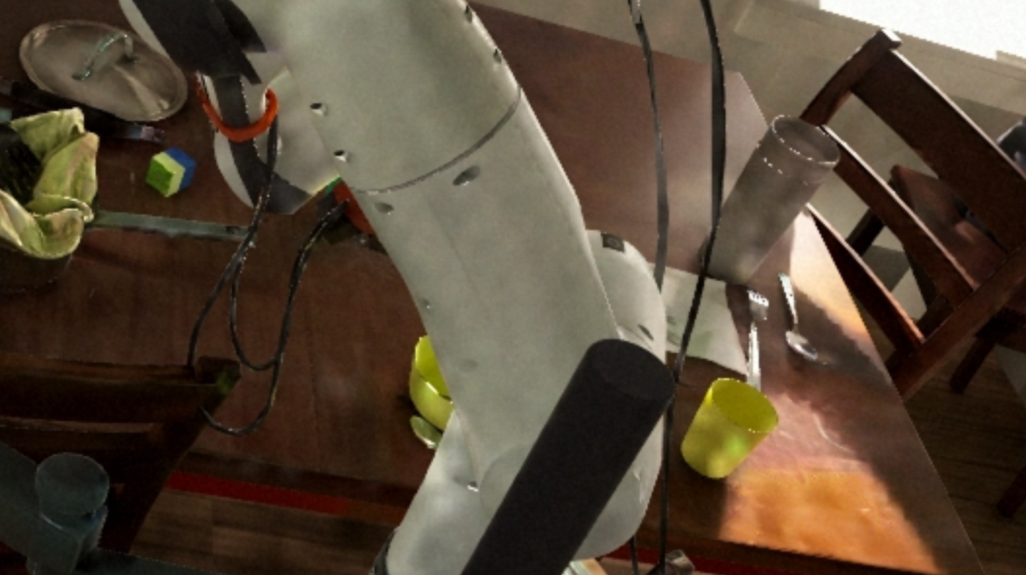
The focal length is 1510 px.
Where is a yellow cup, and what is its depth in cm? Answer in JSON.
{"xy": [728, 443], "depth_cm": 151.9}
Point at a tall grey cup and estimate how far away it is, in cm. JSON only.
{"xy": [732, 262], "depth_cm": 182.9}
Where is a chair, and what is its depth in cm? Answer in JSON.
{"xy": [882, 92], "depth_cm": 209.0}
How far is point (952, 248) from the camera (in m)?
2.804
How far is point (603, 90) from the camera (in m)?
2.115
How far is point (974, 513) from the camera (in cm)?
303.1
